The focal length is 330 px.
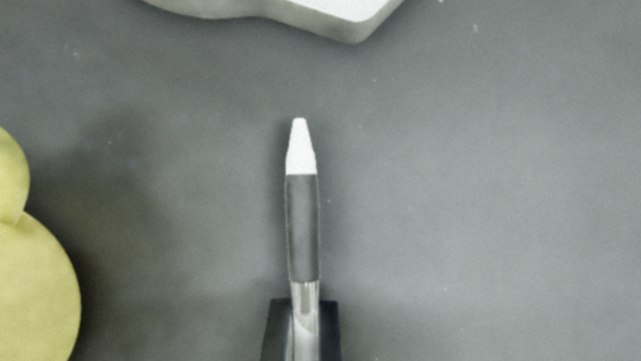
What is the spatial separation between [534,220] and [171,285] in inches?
5.64

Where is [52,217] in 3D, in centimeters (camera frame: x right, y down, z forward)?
(-10.5, 1.5, 12.8)

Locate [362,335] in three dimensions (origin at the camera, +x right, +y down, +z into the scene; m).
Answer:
(0.016, 0.061, 0.130)

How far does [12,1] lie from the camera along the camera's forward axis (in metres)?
0.125

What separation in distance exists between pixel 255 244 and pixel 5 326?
0.075 meters

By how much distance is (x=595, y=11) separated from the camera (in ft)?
0.412

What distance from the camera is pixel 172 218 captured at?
12.8cm

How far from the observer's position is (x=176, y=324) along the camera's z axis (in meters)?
0.129

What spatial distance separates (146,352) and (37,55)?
0.123 metres

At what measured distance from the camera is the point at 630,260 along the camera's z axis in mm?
129

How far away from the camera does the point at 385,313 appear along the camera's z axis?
12.9 cm

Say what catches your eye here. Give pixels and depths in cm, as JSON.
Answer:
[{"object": "white pen", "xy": [301, 278], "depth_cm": 10.4}]

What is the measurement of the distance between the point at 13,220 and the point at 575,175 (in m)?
0.202

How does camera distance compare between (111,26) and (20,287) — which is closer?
(20,287)

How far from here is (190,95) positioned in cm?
12.6

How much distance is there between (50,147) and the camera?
0.416 ft

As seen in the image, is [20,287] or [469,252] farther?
[469,252]
